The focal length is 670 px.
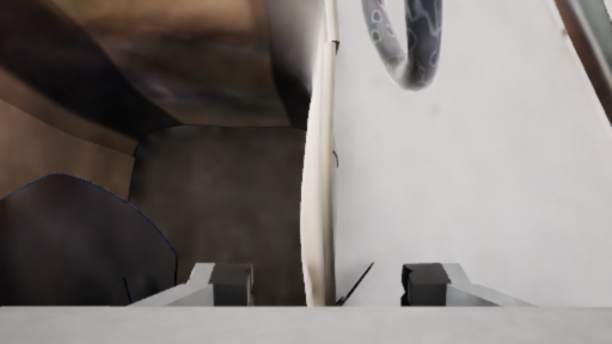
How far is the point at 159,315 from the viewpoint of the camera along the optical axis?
0.120 meters

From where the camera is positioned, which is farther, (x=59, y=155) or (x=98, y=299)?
(x=59, y=155)

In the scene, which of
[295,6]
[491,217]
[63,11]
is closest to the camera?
[295,6]

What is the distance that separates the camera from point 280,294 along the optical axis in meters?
0.376

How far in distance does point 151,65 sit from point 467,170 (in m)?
0.197

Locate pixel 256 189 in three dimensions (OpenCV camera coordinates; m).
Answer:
(-0.029, 0.010, 0.385)

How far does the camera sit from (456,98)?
0.386 m

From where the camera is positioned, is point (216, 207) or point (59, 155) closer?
point (59, 155)

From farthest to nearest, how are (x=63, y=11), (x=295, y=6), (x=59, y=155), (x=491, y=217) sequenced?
(x=491, y=217) > (x=59, y=155) > (x=63, y=11) > (x=295, y=6)

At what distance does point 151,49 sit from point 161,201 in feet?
0.509

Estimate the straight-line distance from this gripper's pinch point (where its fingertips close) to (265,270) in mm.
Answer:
203

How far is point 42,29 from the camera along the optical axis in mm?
219

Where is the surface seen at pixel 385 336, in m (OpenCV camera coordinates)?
(0.013, 0.028, 0.113)

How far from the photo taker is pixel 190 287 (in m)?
0.156

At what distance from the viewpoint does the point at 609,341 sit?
0.363ft

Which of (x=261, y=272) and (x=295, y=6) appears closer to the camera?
(x=295, y=6)

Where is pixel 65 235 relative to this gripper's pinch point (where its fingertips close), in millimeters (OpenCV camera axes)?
(-73, -13, 6)

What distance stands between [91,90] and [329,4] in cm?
16.0

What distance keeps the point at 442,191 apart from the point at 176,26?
205mm

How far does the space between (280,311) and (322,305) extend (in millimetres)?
40

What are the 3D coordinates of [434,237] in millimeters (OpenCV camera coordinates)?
(73, 37, 376)

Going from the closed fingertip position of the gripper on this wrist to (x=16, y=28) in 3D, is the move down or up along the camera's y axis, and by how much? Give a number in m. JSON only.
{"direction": "up", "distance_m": 0.077}

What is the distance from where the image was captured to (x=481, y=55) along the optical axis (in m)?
0.388

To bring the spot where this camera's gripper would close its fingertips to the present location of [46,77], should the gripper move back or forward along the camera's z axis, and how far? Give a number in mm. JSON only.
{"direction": "forward", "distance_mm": 74}

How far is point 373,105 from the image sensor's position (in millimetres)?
388

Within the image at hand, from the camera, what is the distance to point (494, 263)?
373 millimetres

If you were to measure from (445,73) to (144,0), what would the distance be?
8.89 inches
